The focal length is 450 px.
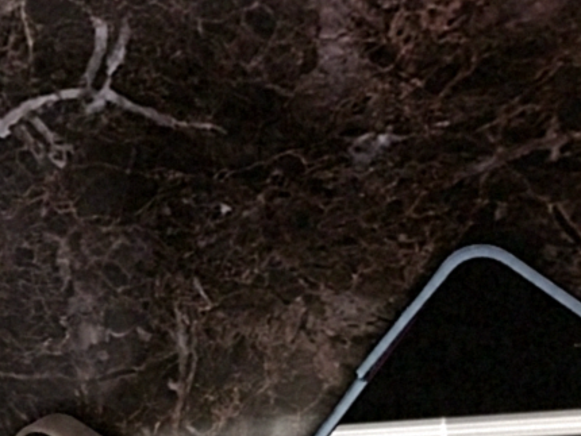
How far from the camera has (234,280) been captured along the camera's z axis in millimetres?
168

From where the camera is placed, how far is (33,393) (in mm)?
203

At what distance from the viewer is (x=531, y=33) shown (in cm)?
12.8

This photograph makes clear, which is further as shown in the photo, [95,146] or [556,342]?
[95,146]

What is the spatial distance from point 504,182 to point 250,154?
0.279 feet

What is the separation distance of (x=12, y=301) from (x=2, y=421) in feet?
0.180

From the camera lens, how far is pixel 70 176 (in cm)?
18.7

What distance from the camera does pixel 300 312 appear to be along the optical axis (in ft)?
0.526

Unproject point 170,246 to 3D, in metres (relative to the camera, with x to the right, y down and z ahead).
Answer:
(-0.042, 0.011, 0.175)

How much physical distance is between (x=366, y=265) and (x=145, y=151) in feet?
0.291

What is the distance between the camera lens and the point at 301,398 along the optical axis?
163 mm

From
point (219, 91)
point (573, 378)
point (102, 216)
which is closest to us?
point (573, 378)

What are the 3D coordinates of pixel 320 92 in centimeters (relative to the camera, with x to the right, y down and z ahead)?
(1.1, -4.0, 15.2)

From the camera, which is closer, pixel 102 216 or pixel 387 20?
pixel 387 20

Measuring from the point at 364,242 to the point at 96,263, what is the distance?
0.340 ft

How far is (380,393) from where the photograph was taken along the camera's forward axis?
0.461ft

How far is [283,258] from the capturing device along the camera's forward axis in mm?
161
